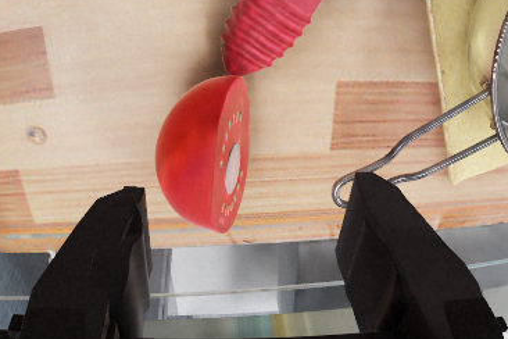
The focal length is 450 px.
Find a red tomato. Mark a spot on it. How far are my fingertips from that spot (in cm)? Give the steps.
Where the fingertips would meet: at (248, 231), depth ≈ 10.9 cm
Red tomato: at (217, 147), depth ≈ 13.2 cm
Ahead = object depth - fingertip depth = 13.2 - 10.9 = 2.3 cm
Right of the fingertips ≈ -0.7 cm
Down from the fingertips ≈ -2.3 cm
Straight-line distance = sqrt(ahead^2 + right^2 + down^2) = sqrt(2.3^2 + (-0.7)^2 + (-2.3)^2) = 3.3 cm
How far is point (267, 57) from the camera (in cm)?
14.8
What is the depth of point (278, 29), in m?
0.14
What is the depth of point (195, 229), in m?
0.21
